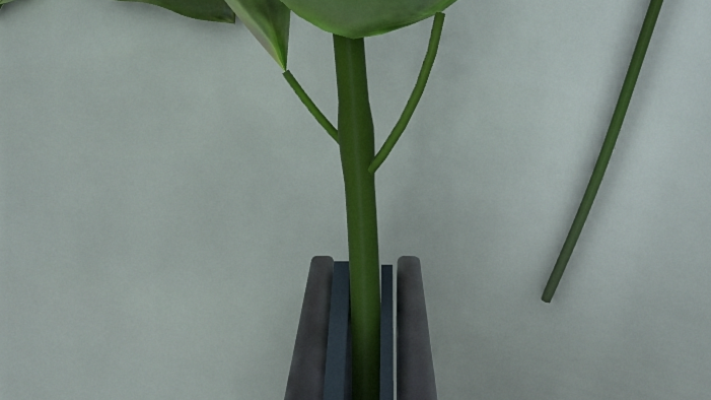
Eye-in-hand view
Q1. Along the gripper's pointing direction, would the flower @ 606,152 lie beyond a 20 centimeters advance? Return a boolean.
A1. False

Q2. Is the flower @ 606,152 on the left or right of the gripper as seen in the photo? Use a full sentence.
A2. Relative to the end effector, the flower @ 606,152 falls on the right.

